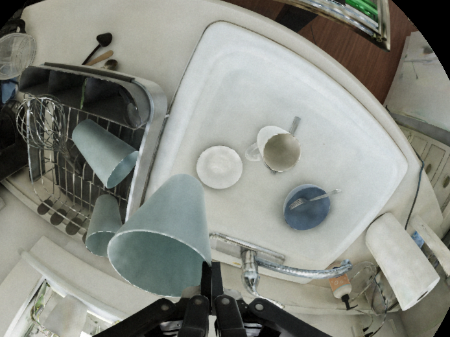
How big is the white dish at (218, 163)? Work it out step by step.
Physical span ~ 13.7 cm
Edges: (196, 166), (242, 166)
Apparent span = 242 - 196 = 46 px
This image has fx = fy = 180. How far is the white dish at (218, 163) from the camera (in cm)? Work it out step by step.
Depth = focal length * physical span / apparent span = 180 * 13.7 / 46 = 53.6 cm
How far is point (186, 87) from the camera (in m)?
0.296
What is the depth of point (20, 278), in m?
0.231
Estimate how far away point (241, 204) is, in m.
0.590
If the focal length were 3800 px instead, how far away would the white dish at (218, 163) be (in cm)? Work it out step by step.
Depth = focal length * physical span / apparent span = 3800 * 13.7 / 46 = 1131.7 cm
